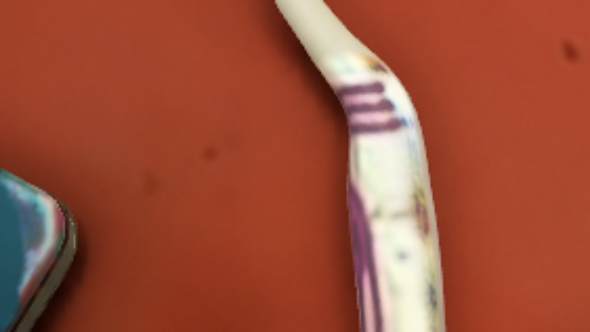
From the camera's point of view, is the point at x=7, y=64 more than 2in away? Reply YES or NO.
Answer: YES.
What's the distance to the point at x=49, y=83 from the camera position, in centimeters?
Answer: 11.9cm.
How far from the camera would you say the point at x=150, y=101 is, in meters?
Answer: 0.117m.
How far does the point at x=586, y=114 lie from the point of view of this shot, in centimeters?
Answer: 11.0cm.
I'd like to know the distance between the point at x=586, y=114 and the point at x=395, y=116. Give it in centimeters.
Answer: 3.0cm.
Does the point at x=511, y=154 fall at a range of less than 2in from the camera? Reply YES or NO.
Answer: NO.
